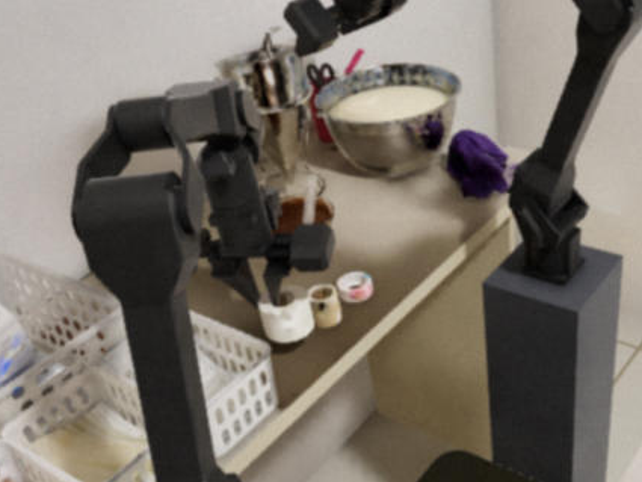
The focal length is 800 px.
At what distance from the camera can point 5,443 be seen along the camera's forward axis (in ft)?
2.703

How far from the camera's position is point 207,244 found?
3.050 ft

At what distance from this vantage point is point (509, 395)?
1.121 meters

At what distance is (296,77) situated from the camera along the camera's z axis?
1216 millimetres

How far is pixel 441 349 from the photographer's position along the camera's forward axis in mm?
1636

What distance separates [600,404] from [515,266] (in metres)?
0.272

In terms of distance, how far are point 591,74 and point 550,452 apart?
0.565 metres

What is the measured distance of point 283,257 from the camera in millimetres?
912

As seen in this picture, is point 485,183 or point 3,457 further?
point 485,183

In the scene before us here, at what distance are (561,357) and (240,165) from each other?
48.9cm

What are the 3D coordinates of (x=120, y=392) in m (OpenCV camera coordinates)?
(-0.217, 0.168, 0.893)

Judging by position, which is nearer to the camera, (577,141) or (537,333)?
(577,141)

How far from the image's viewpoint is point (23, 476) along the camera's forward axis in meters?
0.844

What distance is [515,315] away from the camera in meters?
1.032

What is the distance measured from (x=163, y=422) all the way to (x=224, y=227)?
0.312 metres

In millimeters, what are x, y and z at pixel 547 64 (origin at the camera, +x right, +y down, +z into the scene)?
(534, -411, 1872)
